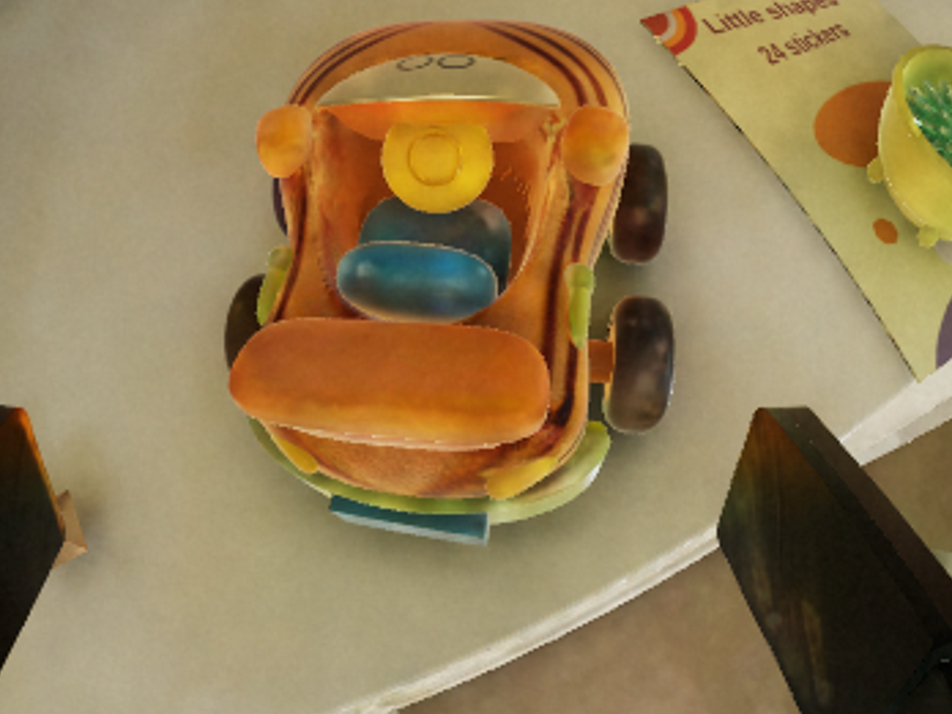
Gripper-to-sticker book near (816,113) alignment offset, please. No need to be exact.
Right by 13 centimetres and up by 3 centimetres.
Gripper needs to face the orange toy car near (471,376). What's the shift across and up/down? No need to be exact.
Right by 1 centimetre and up by 0 centimetres.
How far ahead of the fingertips, in the direction they point, is the yellow-green container near (920,190)? No need to be exact.
7 centimetres.
Say the move that gets the fingers lined up with the yellow-green container near (920,190). No need to be exact.
Right by 14 centimetres and up by 2 centimetres.
